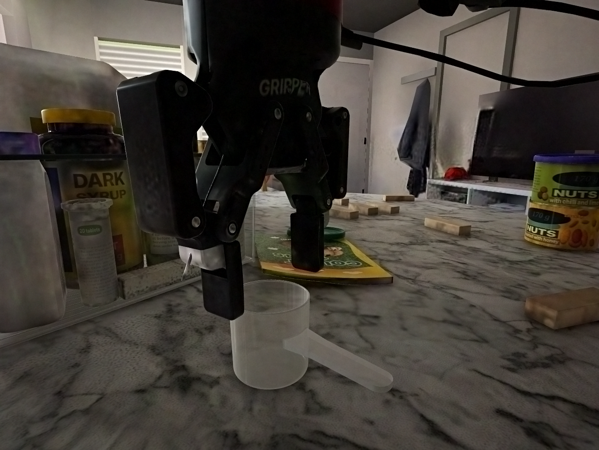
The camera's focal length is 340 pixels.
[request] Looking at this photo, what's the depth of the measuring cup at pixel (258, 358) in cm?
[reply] 17.9 centimetres
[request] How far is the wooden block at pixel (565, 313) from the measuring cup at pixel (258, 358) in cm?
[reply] 22.9 centimetres
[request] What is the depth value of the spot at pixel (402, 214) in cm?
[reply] 70.0 centimetres
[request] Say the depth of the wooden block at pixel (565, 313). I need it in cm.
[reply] 24.7 centimetres
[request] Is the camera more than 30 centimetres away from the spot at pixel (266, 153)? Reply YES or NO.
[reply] NO
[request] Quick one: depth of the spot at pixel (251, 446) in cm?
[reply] 15.0 centimetres
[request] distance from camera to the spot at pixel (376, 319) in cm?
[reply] 26.4 centimetres
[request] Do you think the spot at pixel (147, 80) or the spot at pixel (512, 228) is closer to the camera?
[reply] the spot at pixel (147, 80)
